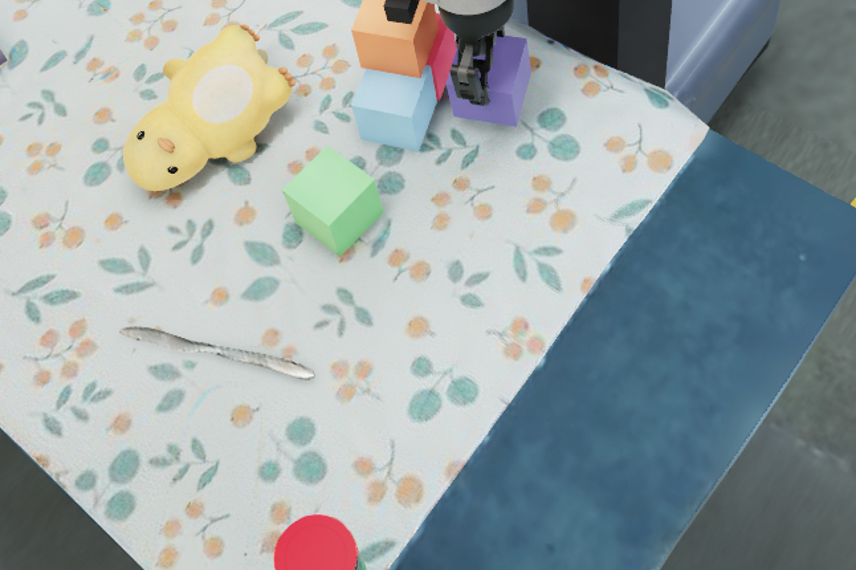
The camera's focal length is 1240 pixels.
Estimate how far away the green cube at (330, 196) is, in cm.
138.4
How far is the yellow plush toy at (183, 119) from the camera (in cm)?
139.0
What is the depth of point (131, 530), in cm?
121.5
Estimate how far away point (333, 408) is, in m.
1.243
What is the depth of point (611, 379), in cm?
120.4
